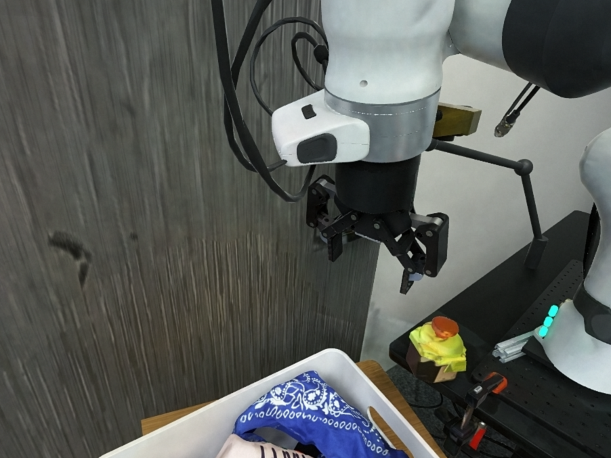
farther from camera: the clamp seen at (x=464, y=431) than the spot at pixel (x=136, y=98)? Yes or no? Answer: Yes
farther from camera: the spot at pixel (x=256, y=51) than the spot at pixel (x=133, y=76)? Yes or no? Answer: No
farther from camera: the spot at pixel (x=314, y=349) than the spot at pixel (x=282, y=394)? Yes or no? Answer: Yes
Can you tell how far the spot at pixel (x=514, y=392) is from the camera, in cm? Answer: 62.9 cm
